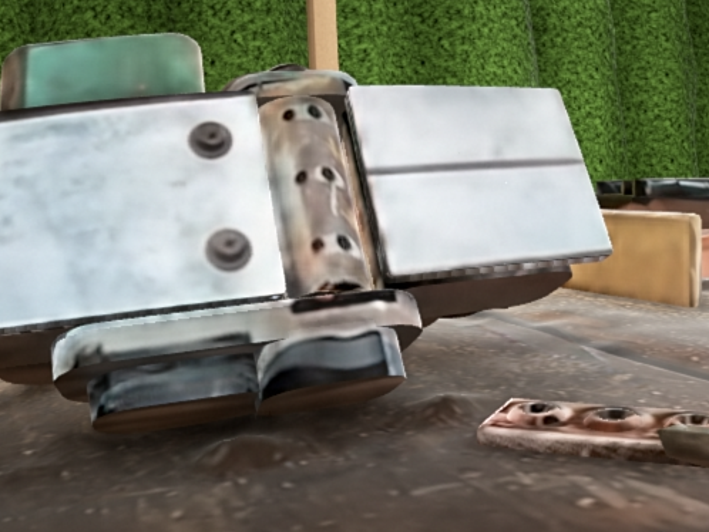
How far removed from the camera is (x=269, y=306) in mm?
242

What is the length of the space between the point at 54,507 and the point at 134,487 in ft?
0.089

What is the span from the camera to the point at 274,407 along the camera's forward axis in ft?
0.840

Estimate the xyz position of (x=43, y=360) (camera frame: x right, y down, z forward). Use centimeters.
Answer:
(-11.6, 3.3, 25.4)

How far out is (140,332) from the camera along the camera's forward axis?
0.228 m

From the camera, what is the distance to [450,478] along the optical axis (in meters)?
0.208

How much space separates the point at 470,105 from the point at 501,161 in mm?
27

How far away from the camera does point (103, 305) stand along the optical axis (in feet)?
0.741

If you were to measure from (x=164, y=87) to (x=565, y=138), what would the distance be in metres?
0.166

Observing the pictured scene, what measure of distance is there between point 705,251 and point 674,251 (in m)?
0.123

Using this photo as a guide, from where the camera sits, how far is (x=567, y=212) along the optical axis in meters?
0.281

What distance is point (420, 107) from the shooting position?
0.930 feet

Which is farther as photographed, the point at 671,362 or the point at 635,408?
the point at 671,362

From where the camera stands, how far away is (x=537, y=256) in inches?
10.62

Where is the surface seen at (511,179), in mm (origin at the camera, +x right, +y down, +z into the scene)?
(61, -34, 281)

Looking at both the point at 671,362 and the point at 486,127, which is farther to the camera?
the point at 671,362

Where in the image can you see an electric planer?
[335,246]

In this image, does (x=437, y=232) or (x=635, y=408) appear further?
(x=437, y=232)
